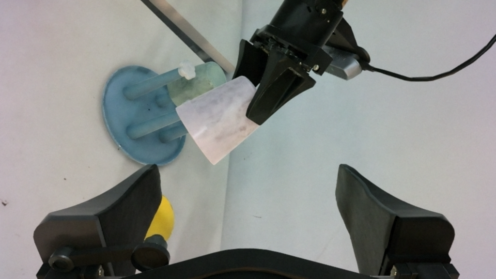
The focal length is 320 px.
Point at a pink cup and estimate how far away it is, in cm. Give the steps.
Position in the image: (200, 115)
Edges: (209, 90), (242, 140)
Span in the image = sqrt((242 - 209)^2 + (140 - 90)^2) = 60 px
True span: about 6.5 cm
Distance from the camera = focal length * true span / span in the image = 320 * 6.5 / 60 = 34.7 cm
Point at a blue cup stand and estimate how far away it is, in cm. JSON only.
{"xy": [138, 135], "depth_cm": 51.5}
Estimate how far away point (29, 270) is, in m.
0.362
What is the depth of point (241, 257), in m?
0.092
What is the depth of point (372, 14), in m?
0.717
